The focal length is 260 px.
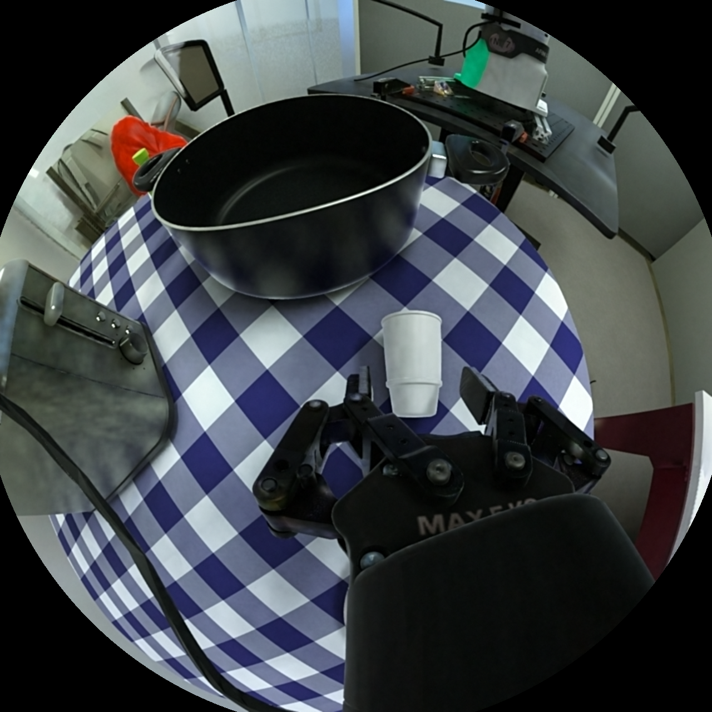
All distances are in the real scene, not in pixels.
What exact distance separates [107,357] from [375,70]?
2.02 m

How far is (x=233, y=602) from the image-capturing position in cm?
14.5

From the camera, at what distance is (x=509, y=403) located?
0.357 ft

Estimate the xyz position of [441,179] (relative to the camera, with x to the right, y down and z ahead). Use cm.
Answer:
(11.2, -23.2, 27.2)

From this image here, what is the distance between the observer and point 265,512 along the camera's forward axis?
2.62 inches

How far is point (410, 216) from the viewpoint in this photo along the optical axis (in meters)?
0.18

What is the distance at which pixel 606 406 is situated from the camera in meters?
0.92

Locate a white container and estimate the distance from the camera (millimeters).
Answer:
(416, 359), 165 millimeters

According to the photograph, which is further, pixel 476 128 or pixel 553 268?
pixel 553 268

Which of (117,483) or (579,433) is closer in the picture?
(579,433)

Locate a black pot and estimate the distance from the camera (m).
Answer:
[341, 176], 0.271 m

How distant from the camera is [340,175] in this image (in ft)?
0.89

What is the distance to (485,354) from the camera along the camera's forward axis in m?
0.21

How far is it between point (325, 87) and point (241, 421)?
589mm

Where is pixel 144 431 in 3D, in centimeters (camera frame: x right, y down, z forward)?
(-17.1, 6.2, 15.4)

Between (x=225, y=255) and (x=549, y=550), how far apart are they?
19.2cm

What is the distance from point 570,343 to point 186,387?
0.39m

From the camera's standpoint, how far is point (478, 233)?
0.24 metres

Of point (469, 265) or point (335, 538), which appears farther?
point (469, 265)
